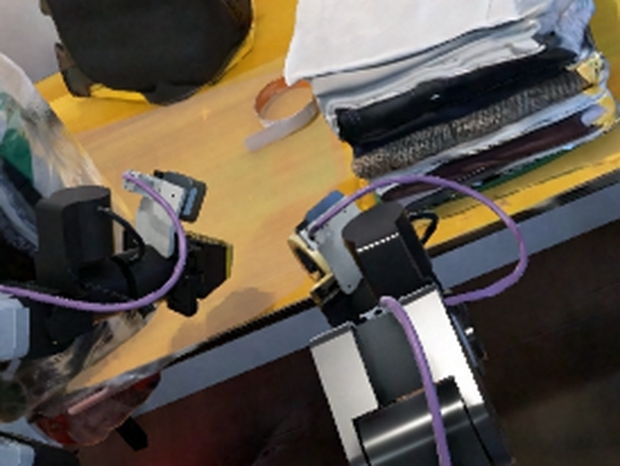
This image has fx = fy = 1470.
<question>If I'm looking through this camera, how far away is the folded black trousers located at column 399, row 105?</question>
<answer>Looks like 1.41 m.</answer>
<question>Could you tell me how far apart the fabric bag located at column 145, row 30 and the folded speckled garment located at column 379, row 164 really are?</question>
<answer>I get 0.46 m.</answer>
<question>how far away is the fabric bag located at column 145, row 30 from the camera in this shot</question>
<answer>I'd say 1.78 m.</answer>
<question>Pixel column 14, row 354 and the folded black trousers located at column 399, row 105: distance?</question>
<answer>Best guess: 0.43 m.</answer>
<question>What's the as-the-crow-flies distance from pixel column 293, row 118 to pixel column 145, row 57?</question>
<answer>approx 0.24 m</answer>
